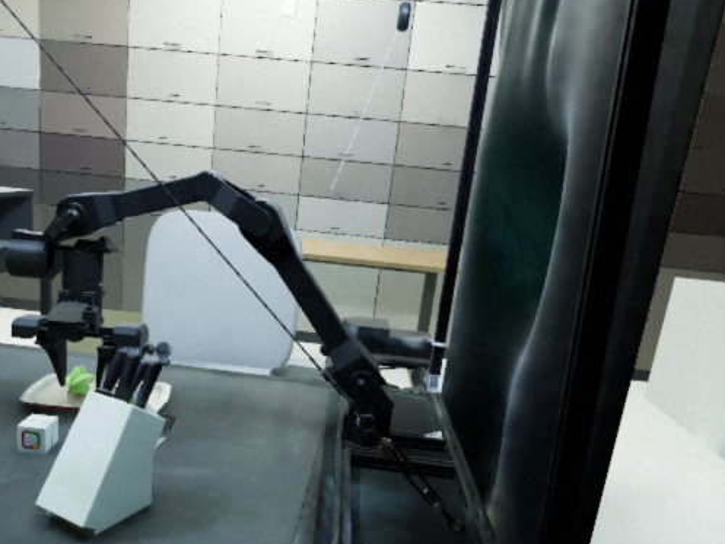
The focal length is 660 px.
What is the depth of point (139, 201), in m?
0.899
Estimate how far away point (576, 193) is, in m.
0.594
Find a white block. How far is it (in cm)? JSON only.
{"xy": [107, 428], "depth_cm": 72.1}
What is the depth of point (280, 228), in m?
0.879
